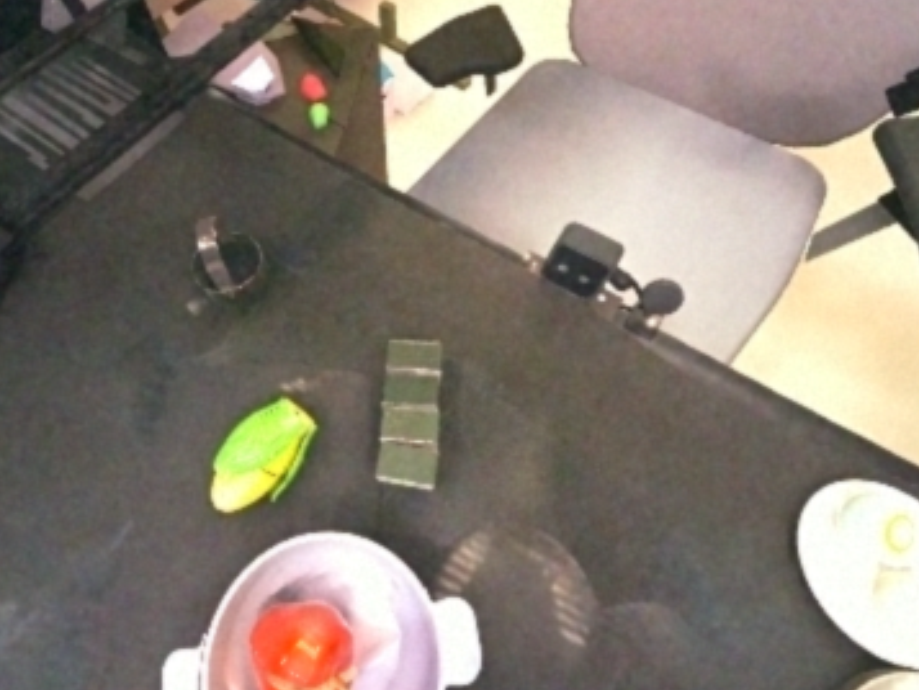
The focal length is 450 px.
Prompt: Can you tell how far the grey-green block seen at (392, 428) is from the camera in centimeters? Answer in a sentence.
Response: In camera coordinates, the grey-green block seen at (392, 428) has a depth of 28.6 cm.

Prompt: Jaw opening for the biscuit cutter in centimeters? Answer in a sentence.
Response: The physical width of the biscuit cutter comes out to 7.3 cm.

